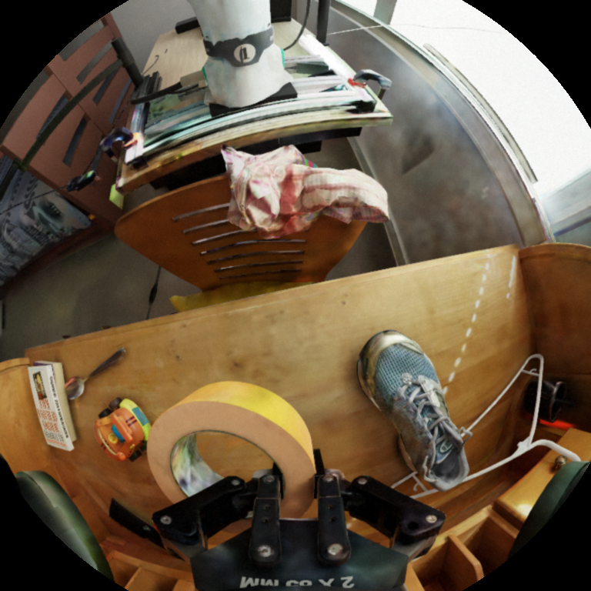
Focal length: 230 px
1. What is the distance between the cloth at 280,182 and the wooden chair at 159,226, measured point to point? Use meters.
distance from the cloth at 280,182 to the wooden chair at 159,226 is roughly 0.225 m
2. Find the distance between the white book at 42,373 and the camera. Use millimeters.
From the lens, the white book at 42,373 is about 246 mm away.
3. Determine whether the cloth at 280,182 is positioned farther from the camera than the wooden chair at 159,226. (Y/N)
N
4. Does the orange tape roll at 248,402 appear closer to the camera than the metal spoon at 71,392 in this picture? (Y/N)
Y
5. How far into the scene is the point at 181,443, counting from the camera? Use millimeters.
In this image, the depth of the point at 181,443 is roughly 127 mm.
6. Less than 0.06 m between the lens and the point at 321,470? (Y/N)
N
